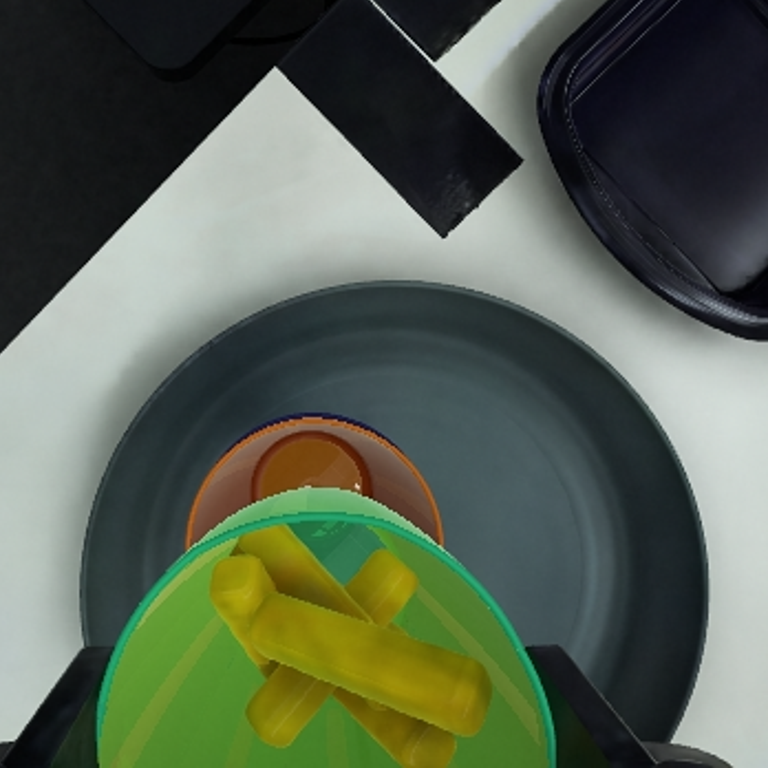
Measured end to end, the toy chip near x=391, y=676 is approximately 5.0 centimetres.
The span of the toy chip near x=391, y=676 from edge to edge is 1.3 centimetres.
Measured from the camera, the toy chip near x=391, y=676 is 13.0 centimetres away.
